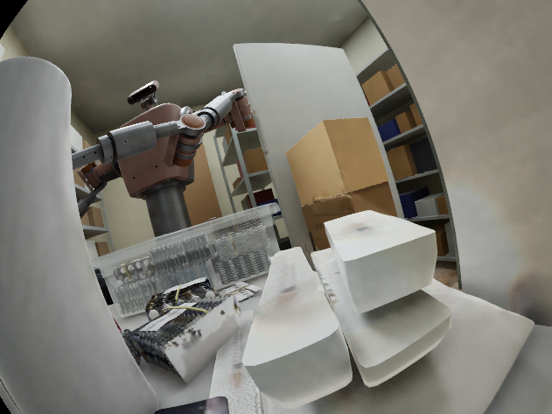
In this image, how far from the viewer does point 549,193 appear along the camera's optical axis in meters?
0.063

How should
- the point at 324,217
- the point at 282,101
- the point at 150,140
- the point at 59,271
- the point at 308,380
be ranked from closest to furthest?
1. the point at 308,380
2. the point at 59,271
3. the point at 150,140
4. the point at 324,217
5. the point at 282,101

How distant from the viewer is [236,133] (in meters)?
1.773

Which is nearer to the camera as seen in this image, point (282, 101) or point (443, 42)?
point (443, 42)

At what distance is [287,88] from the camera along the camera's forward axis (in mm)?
1308

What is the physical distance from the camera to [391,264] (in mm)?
65

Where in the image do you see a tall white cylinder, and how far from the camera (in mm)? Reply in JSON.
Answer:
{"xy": [27, 189], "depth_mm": 68}

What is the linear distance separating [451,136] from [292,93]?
1.358 metres

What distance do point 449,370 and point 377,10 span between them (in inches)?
9.29

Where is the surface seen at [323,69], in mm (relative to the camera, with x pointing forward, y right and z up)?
(1421, 312, 957)

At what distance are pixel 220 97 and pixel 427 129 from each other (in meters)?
0.672

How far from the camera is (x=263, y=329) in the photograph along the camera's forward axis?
2.72 inches

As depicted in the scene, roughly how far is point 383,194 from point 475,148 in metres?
0.821

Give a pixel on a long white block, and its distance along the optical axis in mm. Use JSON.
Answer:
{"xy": [295, 302], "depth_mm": 82}

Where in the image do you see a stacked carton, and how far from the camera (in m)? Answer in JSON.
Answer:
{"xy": [328, 144], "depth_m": 0.819}

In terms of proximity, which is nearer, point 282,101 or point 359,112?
point 282,101

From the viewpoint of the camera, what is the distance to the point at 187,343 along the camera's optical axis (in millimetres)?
143

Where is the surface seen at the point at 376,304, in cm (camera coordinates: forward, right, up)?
(6.8, 3.3, -3.2)

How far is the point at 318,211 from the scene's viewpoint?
1.014 meters

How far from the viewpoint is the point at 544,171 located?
0.064 meters
